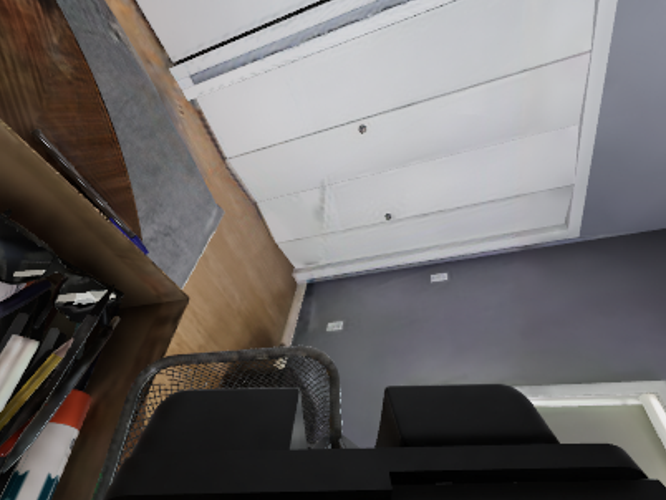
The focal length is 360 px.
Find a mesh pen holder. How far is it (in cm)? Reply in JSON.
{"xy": [126, 413], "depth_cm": 16.3}
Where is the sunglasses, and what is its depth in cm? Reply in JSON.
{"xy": [2, 260], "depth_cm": 22.3}
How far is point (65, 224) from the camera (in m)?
0.259
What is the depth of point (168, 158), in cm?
120.4
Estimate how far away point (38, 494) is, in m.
0.219
